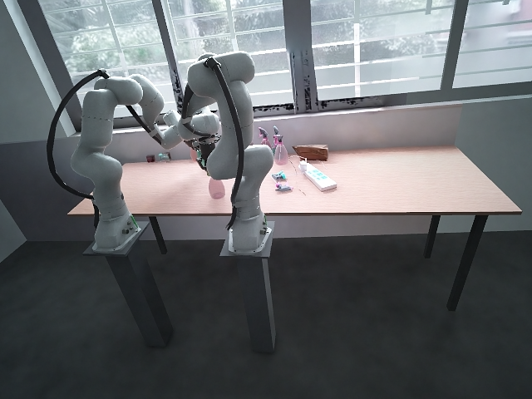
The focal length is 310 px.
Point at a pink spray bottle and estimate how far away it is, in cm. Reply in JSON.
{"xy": [278, 154], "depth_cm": 185.8}
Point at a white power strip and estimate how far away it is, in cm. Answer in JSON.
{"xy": [321, 183], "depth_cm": 161.7}
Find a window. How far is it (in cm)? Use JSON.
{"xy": [304, 78], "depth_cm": 187.2}
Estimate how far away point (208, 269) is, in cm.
224.2
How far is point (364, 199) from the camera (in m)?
1.495
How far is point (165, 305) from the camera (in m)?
1.997
